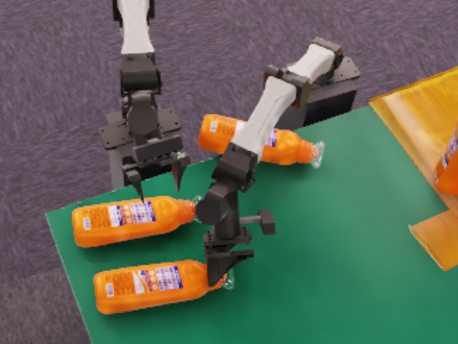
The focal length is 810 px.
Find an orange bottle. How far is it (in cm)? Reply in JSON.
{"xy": [106, 222], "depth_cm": 178.5}
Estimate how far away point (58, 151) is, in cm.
288.2
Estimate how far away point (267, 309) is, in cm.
173.7
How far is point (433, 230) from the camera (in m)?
1.847
